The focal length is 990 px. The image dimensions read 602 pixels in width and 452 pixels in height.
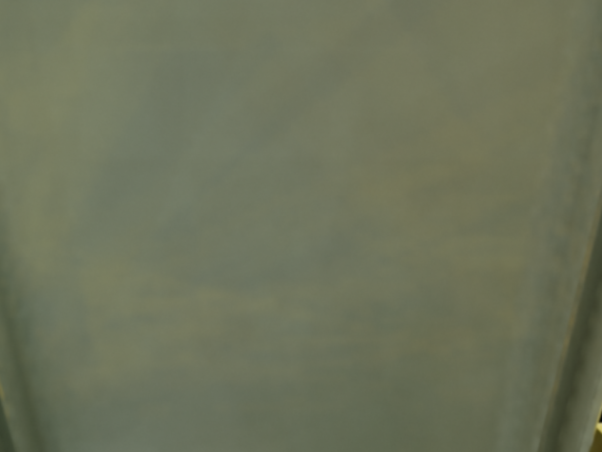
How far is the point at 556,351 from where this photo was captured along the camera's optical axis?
0.08 m

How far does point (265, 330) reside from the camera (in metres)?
0.08

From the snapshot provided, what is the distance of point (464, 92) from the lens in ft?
0.23

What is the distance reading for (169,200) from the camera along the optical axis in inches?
2.98

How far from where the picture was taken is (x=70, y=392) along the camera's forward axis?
0.09m

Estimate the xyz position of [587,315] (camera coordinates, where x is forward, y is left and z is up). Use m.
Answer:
(0.082, -0.024, -0.007)

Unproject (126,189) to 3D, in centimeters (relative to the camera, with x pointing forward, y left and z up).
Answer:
(7.5, 1.3, 0.3)

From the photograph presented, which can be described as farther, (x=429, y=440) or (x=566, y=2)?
(x=429, y=440)

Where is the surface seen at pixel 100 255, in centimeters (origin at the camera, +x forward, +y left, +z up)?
(7.9, 1.6, -0.2)

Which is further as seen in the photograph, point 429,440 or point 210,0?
point 429,440

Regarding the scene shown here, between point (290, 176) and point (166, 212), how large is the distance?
0.01 meters

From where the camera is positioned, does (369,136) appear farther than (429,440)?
No

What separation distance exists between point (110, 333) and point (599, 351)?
41mm

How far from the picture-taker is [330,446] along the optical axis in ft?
0.31

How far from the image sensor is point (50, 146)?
7.3 cm

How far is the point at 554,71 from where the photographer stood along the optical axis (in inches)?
2.73

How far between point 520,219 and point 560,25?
0.02 meters

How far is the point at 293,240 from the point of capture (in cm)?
7.8

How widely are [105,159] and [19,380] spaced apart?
0.080 ft
